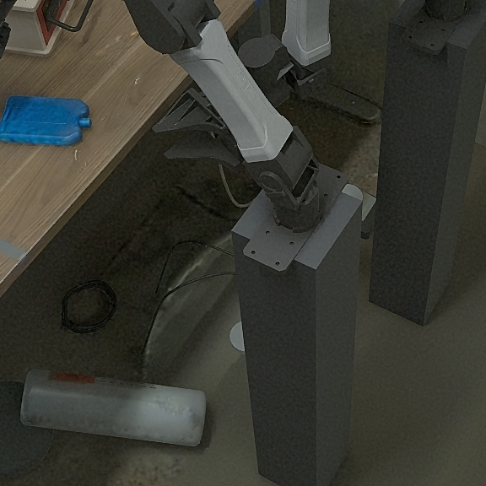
Input: camera to the blue ice pack distance pls
(in feet)
Output: 5.3 ft
Input: Measure longest side of the blue ice pack. (in feet)
Output: 0.5 ft
